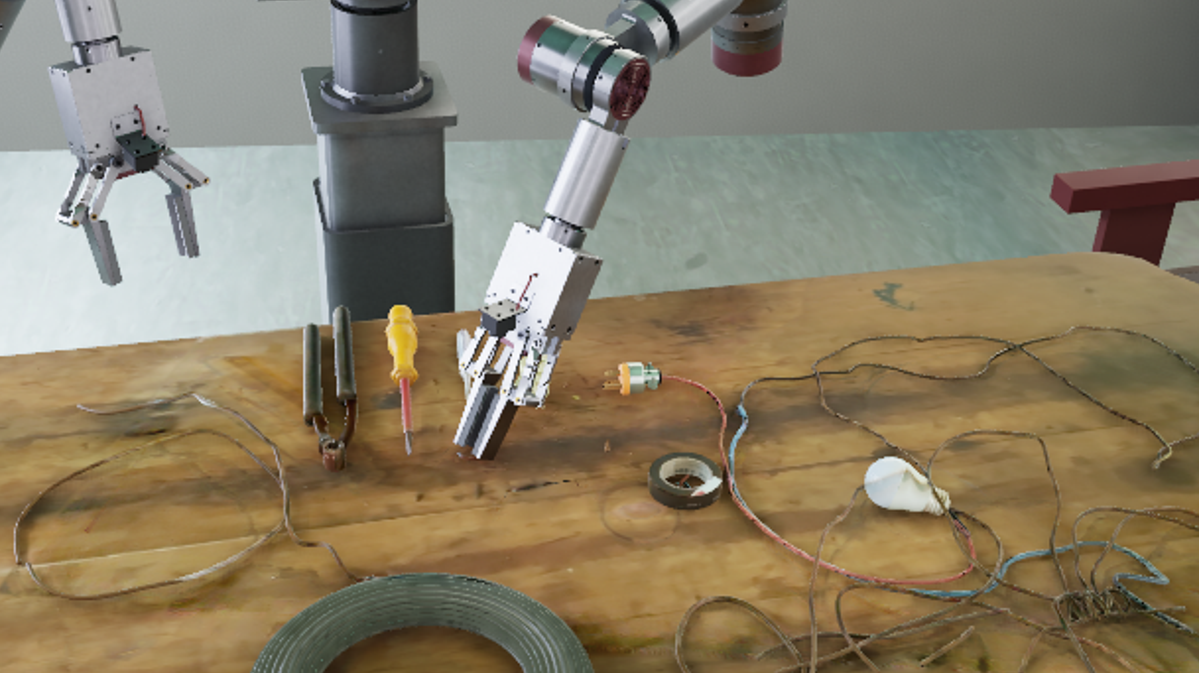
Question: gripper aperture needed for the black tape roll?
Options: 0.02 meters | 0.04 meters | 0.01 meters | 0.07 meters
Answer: 0.07 meters

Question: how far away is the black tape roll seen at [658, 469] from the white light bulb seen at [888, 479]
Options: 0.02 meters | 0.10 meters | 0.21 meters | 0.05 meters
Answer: 0.21 meters

